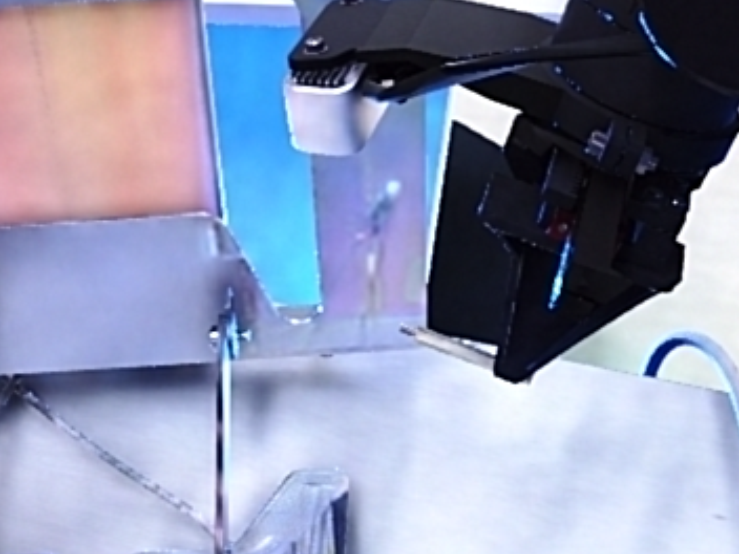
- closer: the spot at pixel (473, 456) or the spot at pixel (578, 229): the spot at pixel (578, 229)
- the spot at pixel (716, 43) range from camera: 32.5 cm
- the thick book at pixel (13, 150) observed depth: 54.9 cm
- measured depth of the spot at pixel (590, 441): 61.7 cm
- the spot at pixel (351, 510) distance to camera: 59.0 cm
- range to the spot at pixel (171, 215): 57.1 cm
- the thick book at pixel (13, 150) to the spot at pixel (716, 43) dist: 31.0 cm
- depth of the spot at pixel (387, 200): 57.2 cm
